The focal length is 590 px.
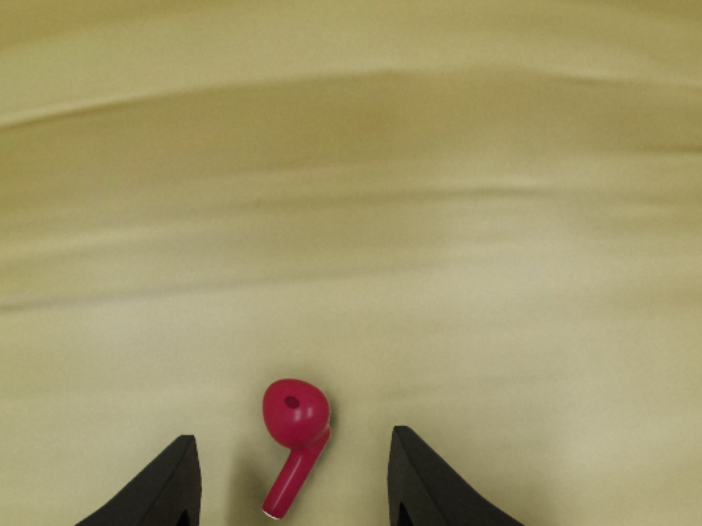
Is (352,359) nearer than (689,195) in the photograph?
Yes

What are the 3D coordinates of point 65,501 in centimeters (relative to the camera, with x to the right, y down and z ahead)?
(-7.2, 5.9, 12.9)

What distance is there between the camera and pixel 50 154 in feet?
0.501

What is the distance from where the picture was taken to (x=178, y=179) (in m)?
0.153

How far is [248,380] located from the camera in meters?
0.141

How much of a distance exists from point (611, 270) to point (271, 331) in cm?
9.5

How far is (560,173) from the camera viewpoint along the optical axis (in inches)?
6.41

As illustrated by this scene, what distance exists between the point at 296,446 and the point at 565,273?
3.35 inches

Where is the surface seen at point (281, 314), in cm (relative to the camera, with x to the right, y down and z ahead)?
(-1.7, 1.3, 14.6)

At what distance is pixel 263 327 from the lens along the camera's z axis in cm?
14.5

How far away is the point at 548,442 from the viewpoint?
14.3cm

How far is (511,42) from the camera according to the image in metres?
0.174

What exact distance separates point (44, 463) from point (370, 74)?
0.455 ft

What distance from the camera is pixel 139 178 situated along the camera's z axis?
6.00 inches

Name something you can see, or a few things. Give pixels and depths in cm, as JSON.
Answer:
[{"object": "magenta earbud", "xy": [290, 405], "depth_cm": 12.9}]

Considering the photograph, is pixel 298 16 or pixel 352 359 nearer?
pixel 352 359

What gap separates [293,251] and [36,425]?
81mm
